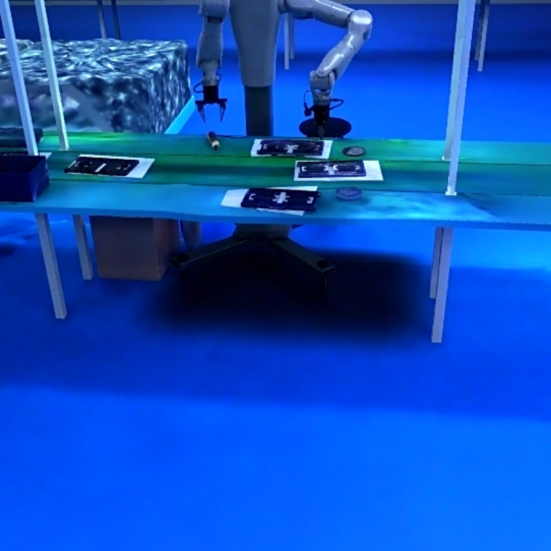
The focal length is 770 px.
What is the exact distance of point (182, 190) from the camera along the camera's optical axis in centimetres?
305.4

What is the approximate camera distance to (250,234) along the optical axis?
3835mm

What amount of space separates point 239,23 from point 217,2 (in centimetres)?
29.1

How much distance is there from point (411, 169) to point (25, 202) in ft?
5.107

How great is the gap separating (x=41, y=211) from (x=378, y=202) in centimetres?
130.1

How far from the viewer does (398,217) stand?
280.0cm

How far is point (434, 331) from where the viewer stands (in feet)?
10.644

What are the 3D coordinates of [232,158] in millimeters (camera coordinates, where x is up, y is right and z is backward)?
(511, -188, -3352)

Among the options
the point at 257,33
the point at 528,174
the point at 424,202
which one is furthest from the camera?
the point at 257,33

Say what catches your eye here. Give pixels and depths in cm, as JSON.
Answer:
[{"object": "green conveyor belt", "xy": [283, 169], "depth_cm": 322.7}, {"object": "dark blue bin", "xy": [16, 186], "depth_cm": 296.3}]

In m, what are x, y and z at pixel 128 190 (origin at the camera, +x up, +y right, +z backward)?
(0.340, -0.588, -3.068)

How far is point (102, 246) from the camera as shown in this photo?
3720 millimetres

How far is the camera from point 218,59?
10.947ft

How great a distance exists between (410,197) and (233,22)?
1.156 meters

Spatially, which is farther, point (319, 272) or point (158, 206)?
point (319, 272)

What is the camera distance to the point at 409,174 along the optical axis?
10.321ft

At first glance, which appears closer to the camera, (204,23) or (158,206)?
(158,206)

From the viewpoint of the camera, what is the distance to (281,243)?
379.1 cm
